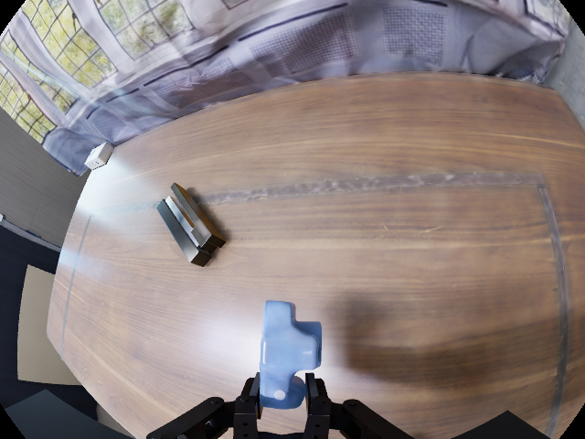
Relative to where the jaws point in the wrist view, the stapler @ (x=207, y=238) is 0.120 meters up.
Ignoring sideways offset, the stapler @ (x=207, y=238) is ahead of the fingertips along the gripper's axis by 0.136 meters.
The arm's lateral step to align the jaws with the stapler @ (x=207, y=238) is 0.106 meters to the left.
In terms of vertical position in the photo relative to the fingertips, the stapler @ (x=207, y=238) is further up.
